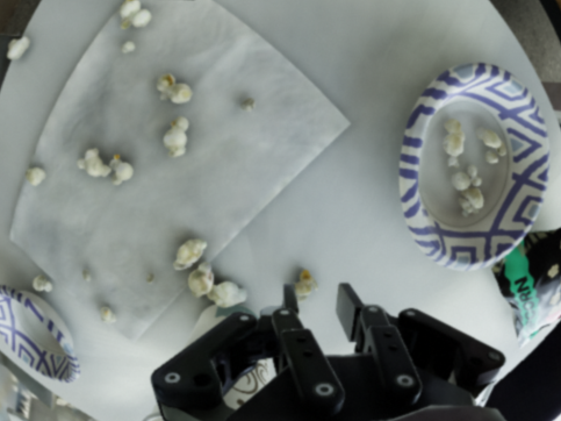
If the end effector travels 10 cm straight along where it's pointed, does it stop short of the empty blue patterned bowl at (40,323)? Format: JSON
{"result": false}
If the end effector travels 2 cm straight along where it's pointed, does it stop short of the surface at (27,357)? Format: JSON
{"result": true}
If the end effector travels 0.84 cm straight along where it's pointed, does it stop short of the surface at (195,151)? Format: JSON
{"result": true}
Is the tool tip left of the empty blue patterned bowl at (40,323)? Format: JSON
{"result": false}
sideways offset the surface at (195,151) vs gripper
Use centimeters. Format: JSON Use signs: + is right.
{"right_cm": -7.8}
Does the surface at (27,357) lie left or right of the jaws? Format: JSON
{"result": "left"}
